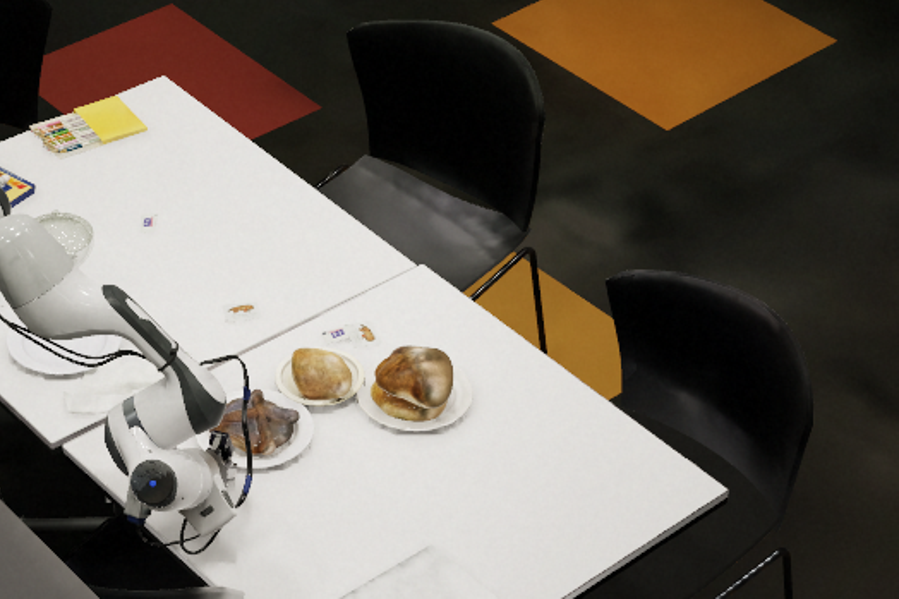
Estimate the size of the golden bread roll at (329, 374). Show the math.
Real size ≈ 9.6 cm
Edge pixels: (291, 374), (351, 374)
Apparent size = 351 - 291 = 60 px
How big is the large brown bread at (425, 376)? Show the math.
Real size ≈ 11.9 cm
Edge pixels: (384, 359), (452, 387)
Apparent size = √((452 - 384)² + (387 - 359)²) = 74 px
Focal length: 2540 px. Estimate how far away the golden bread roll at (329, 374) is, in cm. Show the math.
Distance = focal length · real size / apparent size = 2540 · 9.6 / 60 = 406.4 cm
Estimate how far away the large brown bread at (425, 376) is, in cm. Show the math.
Distance = focal length · real size / apparent size = 2540 · 11.9 / 74 = 408.5 cm
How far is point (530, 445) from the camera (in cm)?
401.8
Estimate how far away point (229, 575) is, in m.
3.778
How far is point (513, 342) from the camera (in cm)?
422.4
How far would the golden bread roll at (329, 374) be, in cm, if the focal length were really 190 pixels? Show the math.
Distance = focal length · real size / apparent size = 190 · 9.6 / 60 = 30.4 cm
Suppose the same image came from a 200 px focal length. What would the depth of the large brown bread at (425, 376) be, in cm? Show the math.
Distance = focal length · real size / apparent size = 200 · 11.9 / 74 = 32.2 cm
